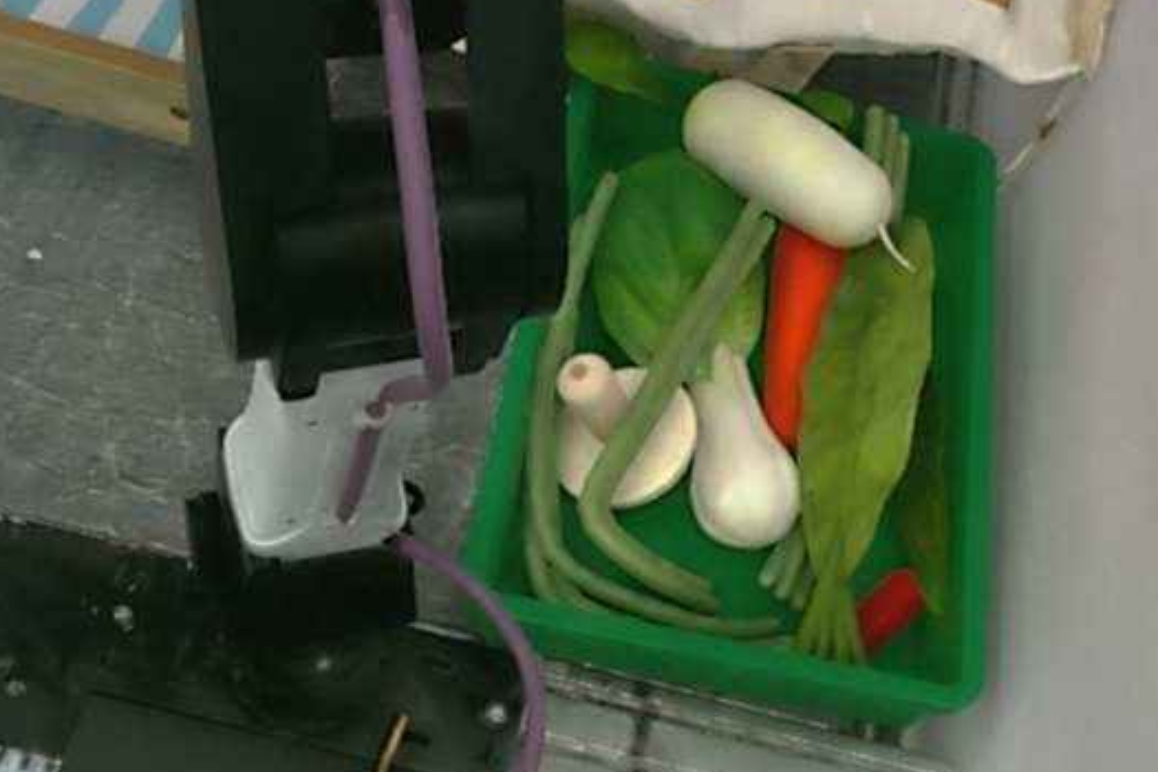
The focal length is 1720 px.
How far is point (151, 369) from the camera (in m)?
0.876
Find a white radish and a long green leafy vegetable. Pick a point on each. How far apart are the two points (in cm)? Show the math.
White radish: at (744, 118), depth ≈ 92.7 cm
Long green leafy vegetable: at (850, 378), depth ≈ 88.8 cm
Gap in the image plane ≈ 15.2 cm
Depth gap = 92.7 - 88.8 = 3.9 cm
Total distance = √(gap in the image plane² + depth gap²) = √(15.2² + 3.9²) = 15.7 cm
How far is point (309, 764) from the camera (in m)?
0.769
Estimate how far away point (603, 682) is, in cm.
82.6
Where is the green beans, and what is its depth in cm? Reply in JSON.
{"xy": [603, 470], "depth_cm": 81.7}
